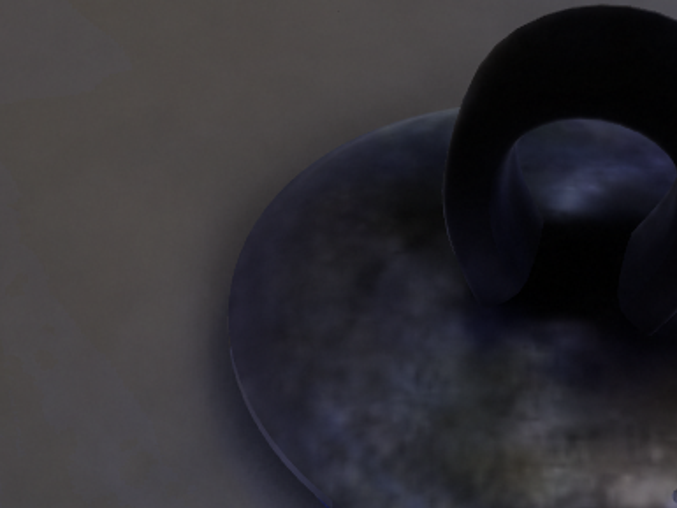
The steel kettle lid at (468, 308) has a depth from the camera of 0.30 m.
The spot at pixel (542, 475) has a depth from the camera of 0.29 m.
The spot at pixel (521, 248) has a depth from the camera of 0.30 m.
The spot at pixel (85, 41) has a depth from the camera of 0.35 m.
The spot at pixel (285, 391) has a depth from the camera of 0.30 m.
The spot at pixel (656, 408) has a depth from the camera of 0.29 m.
